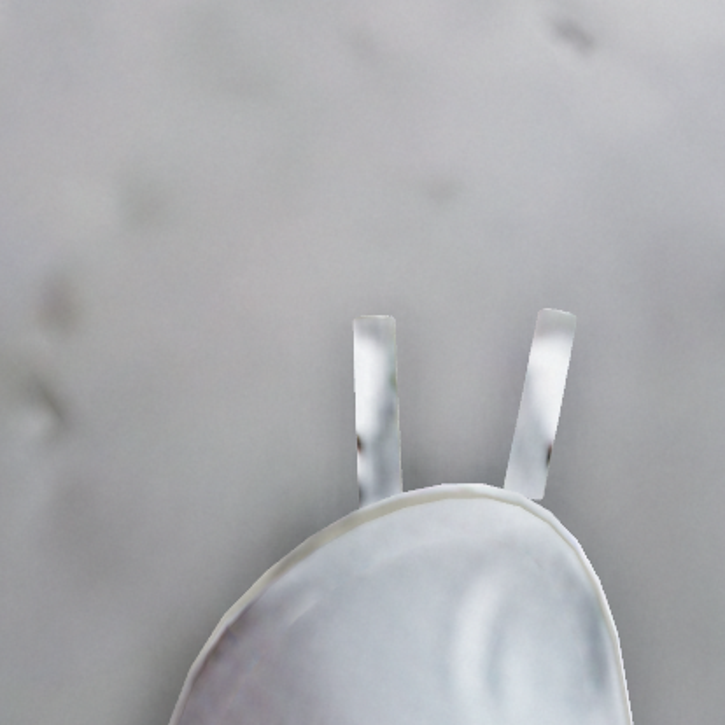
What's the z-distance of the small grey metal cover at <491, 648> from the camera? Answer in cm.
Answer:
7.7
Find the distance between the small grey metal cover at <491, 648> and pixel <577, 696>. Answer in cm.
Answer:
1.0
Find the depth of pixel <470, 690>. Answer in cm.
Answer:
7.6
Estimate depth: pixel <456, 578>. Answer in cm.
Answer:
7.9
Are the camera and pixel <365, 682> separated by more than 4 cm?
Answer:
yes
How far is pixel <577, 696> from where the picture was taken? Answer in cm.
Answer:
7.6
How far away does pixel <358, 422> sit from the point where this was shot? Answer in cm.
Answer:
8.9
